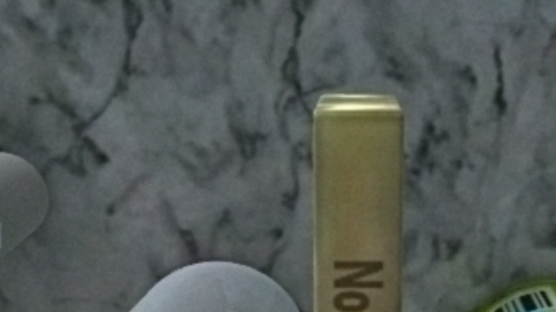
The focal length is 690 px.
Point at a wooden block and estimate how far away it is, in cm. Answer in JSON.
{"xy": [351, 154], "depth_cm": 11.6}
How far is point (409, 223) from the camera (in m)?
0.33
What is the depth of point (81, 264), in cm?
33.1
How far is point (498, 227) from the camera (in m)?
0.33
